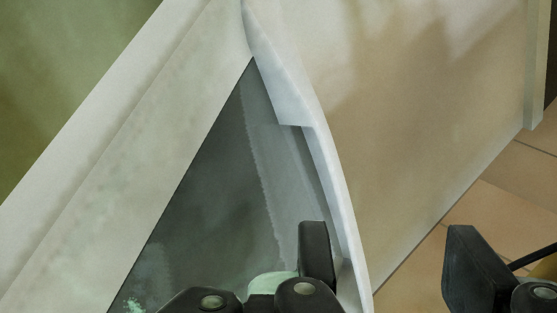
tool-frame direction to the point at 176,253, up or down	down
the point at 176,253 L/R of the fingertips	left
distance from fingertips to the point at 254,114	3.9 in
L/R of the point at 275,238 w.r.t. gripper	left
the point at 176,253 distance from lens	8.0 in
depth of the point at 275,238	10.6 in
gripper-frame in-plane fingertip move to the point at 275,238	left by 1.2 in, down by 1.4 in
